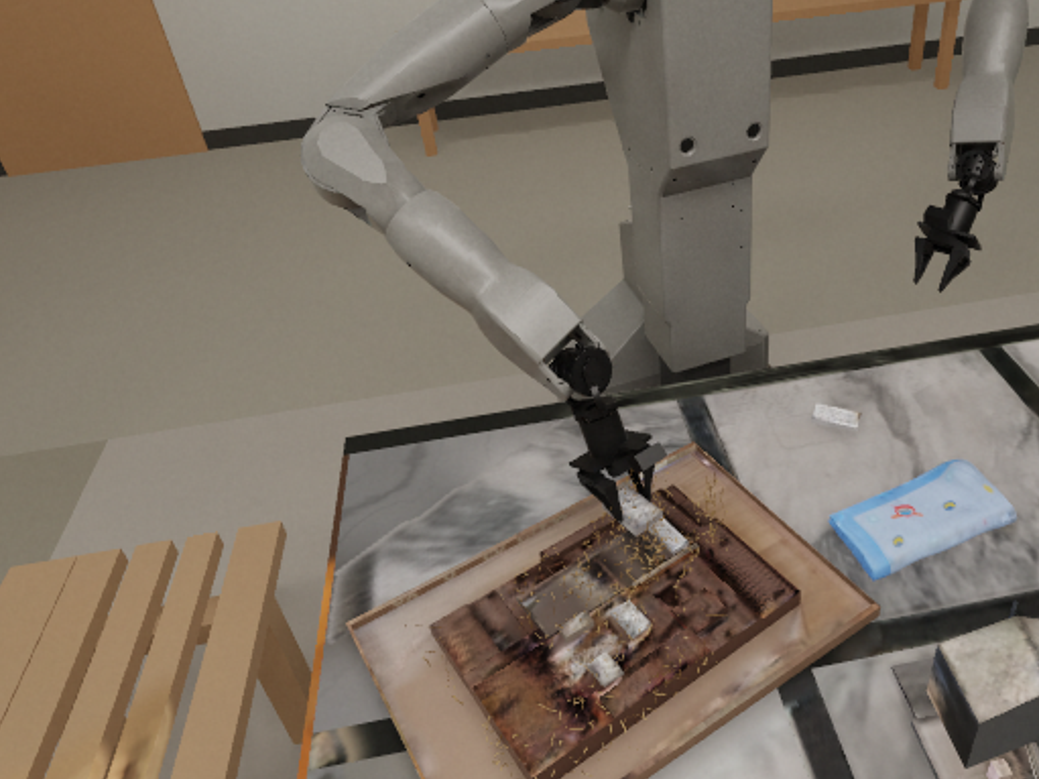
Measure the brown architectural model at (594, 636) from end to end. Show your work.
Real span ≈ 43.5 cm
Edges: (482, 711), (741, 540)
Span in pixels = √((741 − 482)² + (711 − 540)²) = 310 px
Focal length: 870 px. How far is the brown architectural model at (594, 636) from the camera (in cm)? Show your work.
Distance from the camera = focal length × real span / span in pixels = 870 × 43.5 / 310 = 122.1 cm
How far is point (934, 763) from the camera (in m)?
1.030
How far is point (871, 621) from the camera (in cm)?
120.6
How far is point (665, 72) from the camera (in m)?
1.322
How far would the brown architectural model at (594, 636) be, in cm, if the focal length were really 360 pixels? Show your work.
Distance from the camera = focal length × real span / span in pixels = 360 × 43.5 / 310 = 50.5 cm
